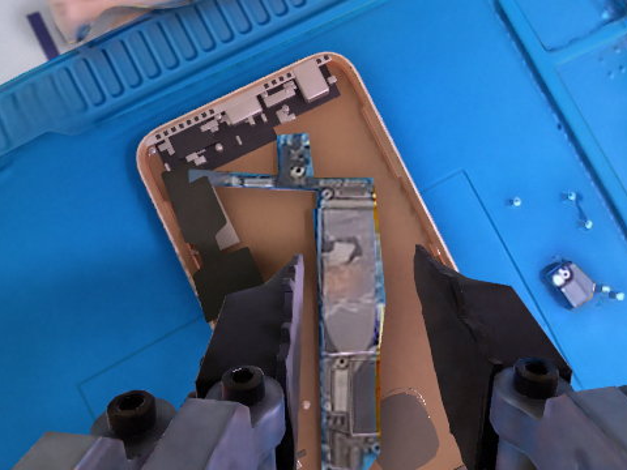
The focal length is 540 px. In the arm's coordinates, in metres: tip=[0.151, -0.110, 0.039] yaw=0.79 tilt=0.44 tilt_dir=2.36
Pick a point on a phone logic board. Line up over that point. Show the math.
Phone logic board: at (359, 265)
Spot straight below the gripper: (352, 262)
Error right in the picture ≈ 0.002 m
Error up in the picture ≈ -0.001 m
Picture right, in the arm's axes = (cos(yaw), sin(yaw)) = (cos(0.79), sin(0.79)) = (0.704, 0.710)
Picture up, in the arm's axes = (-sin(yaw), cos(yaw)) = (-0.710, 0.704)
Move = error right · picture right + error up · picture up = 0.002 · (0.704, 0.710) + (-0.001) · (-0.710, 0.704) = (0.002, 0.001) m
New position = tip + move = (0.151, -0.110) + (0.002, 0.001) = (0.153, -0.109) m
Length of the move = √(0.002² + 0.001²) = 0.002 m
Lined up before moving (within 0.02 m)? 0.002 < 0.02, so yes
